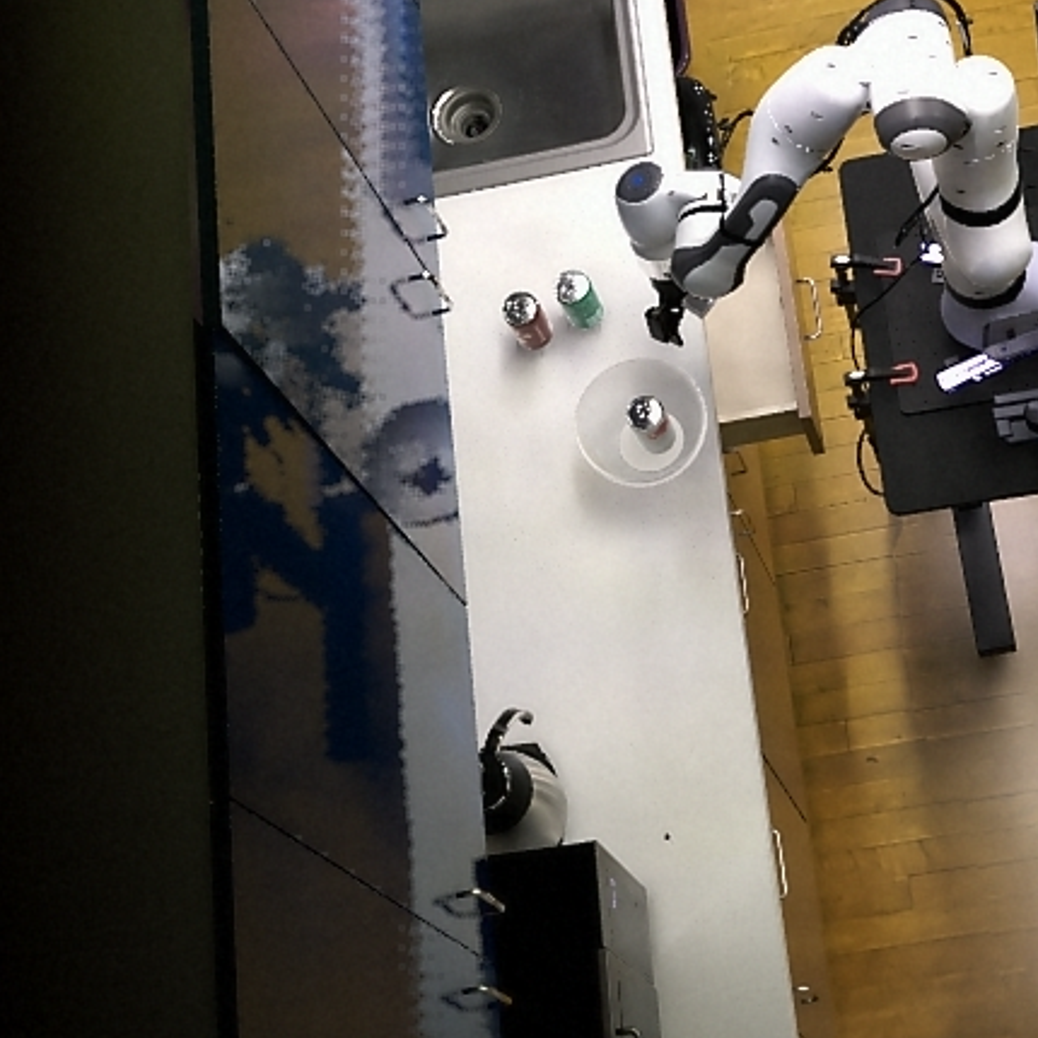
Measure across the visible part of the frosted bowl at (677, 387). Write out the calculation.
Real size ~ 19.6 cm
Opposite edges: (575, 422), (706, 422)
Size in the image = 706 - 575 = 131 px
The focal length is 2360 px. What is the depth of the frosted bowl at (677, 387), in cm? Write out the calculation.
Distance = focal length * real size / size in the image = 2360 * 19.6 / 131 = 353.1 cm
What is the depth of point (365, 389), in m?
2.588
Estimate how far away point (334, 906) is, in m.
2.172
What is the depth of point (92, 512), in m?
1.821
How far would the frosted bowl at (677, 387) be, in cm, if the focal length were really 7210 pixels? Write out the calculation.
Distance = focal length * real size / size in the image = 7210 * 19.6 / 131 = 1078.7 cm
